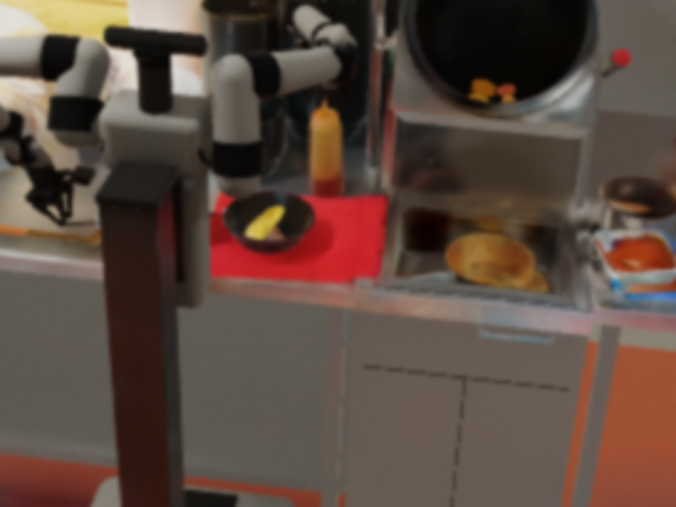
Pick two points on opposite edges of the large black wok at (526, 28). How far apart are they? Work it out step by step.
Real size ~ 41.6 cm
Opposite edges: (399, 16), (598, 36)
Apparent size = sqrt((598 - 399)**2 + (36 - 16)**2) = 200 px
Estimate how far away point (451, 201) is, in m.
2.880
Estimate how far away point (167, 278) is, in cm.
216.3
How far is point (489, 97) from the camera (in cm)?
283.2
